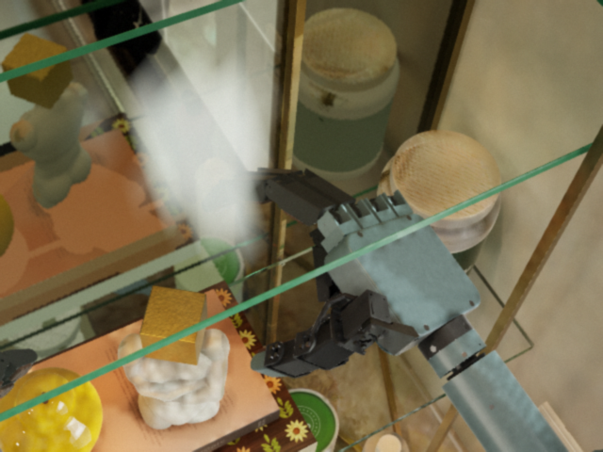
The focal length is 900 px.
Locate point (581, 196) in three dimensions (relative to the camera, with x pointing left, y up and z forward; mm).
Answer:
(-203, 22, 653)

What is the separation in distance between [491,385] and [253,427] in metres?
0.342

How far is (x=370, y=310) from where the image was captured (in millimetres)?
598

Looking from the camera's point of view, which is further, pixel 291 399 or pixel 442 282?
pixel 291 399

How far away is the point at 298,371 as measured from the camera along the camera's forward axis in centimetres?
66.4

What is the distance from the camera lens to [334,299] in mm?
627

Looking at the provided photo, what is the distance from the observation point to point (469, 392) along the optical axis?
63.3cm

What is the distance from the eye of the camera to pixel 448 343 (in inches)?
25.30

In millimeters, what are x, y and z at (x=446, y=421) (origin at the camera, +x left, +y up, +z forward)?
(-168, -227, 1047)

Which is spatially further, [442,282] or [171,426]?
[171,426]

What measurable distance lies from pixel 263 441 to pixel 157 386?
160 millimetres

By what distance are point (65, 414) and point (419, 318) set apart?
0.346 m

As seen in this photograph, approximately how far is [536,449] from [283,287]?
0.221 metres

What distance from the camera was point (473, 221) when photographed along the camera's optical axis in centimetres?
89.9

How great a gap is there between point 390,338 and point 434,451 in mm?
570

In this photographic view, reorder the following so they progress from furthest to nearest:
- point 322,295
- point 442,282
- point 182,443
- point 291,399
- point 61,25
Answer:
point 291,399
point 182,443
point 322,295
point 442,282
point 61,25

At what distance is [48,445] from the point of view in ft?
2.616

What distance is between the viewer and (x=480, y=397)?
0.630m

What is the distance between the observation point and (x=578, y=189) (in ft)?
2.113

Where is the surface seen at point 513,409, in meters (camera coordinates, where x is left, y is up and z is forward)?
(-0.147, -0.127, 0.625)

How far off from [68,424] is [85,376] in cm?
32.8

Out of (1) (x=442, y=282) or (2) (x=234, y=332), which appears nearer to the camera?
(1) (x=442, y=282)

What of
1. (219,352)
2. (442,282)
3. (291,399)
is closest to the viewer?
(442,282)
